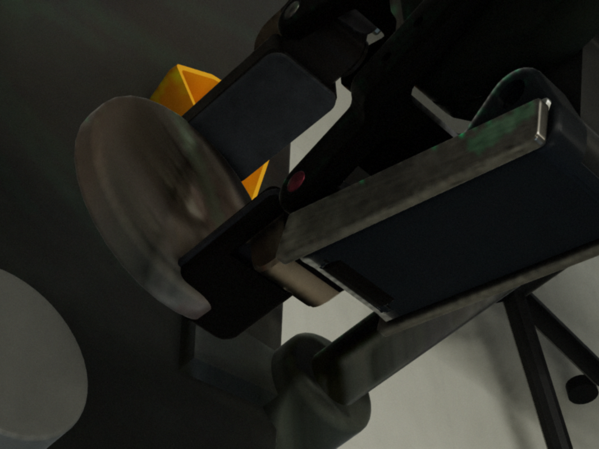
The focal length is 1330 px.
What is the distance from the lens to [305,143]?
90.39 inches

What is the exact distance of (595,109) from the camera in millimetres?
226

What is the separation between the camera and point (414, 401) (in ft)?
6.708

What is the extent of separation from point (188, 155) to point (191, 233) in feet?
0.086

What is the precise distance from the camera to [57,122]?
0.464m

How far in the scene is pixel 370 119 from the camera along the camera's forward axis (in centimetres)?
25.5

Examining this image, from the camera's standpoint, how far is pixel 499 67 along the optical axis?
0.242 meters

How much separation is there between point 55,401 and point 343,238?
8.2 centimetres

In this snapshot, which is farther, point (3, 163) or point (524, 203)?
point (3, 163)

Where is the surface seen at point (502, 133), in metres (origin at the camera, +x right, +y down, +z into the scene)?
(0.033, -0.015, 0.215)

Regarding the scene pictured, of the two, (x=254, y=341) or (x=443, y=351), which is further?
(x=443, y=351)

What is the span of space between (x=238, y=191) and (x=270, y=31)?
3.9 cm

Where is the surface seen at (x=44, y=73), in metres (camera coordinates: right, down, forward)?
(-0.091, -0.054, 0.477)

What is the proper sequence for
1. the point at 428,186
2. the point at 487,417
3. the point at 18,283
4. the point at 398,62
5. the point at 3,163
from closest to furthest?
the point at 428,186 < the point at 398,62 < the point at 18,283 < the point at 3,163 < the point at 487,417

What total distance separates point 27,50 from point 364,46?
0.198 meters

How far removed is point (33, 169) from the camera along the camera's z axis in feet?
1.436

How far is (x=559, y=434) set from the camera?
2.122m

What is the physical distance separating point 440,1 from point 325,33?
61 mm

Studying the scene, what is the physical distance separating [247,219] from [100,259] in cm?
17.1

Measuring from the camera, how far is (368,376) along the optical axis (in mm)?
443

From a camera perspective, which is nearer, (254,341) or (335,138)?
(335,138)

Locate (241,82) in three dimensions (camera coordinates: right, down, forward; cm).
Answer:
(-1.4, -3.3, 31.5)

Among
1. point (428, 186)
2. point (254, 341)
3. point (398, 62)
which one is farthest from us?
point (254, 341)
